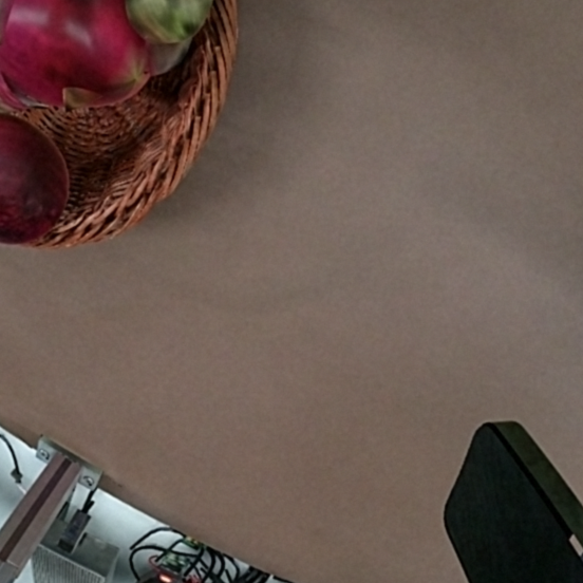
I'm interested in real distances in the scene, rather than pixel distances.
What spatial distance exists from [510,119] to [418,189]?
74mm

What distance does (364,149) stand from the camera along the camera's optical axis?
273 mm

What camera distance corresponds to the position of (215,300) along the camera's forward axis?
33.6 centimetres

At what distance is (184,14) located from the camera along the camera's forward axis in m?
0.17

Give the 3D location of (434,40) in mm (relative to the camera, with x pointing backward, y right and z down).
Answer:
(-237, 86, -144)

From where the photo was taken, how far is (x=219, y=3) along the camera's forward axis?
18.6 centimetres

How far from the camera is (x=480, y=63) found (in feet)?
0.78

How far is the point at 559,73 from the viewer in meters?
0.23

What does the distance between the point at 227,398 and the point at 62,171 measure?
0.23 metres

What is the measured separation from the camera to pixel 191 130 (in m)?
0.22

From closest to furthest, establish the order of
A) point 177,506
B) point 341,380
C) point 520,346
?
1. point 520,346
2. point 341,380
3. point 177,506

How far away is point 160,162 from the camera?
0.22 metres

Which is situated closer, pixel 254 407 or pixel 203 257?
pixel 203 257

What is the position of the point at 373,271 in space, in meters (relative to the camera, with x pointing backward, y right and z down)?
(-0.308, 0.054, -0.013)

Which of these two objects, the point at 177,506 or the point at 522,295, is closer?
the point at 522,295

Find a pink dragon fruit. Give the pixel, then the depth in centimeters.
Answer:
(36, 35), 15.0 centimeters

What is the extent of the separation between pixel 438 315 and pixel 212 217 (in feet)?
0.55

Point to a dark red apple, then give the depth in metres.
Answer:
[22,200], 0.210 metres

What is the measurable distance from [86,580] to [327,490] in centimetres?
40.7
